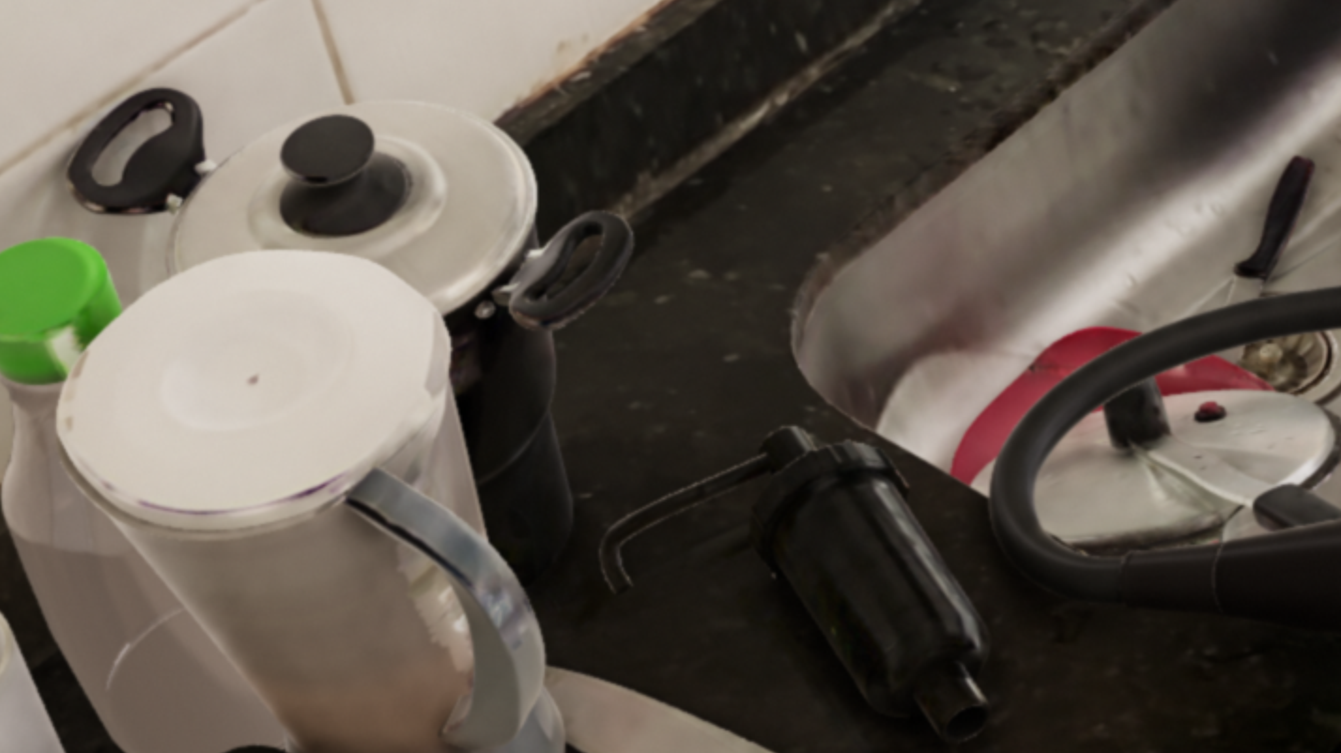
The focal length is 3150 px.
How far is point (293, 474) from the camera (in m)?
1.097
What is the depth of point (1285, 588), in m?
1.252
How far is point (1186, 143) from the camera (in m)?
1.708
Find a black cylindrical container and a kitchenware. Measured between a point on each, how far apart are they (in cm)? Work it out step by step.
Black cylindrical container: pixel (810, 504), depth ≈ 131.4 cm
Kitchenware: pixel (220, 417), depth ≈ 112.5 cm
Offset in the image plane ≈ 19.9 cm
Depth offset = 131.4 - 112.5 = 18.9 cm
Distance = √(offset in the image plane² + depth offset²) = √(19.9² + 18.9²) = 27.4 cm
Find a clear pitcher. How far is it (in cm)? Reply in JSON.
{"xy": [421, 656], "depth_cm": 119.3}
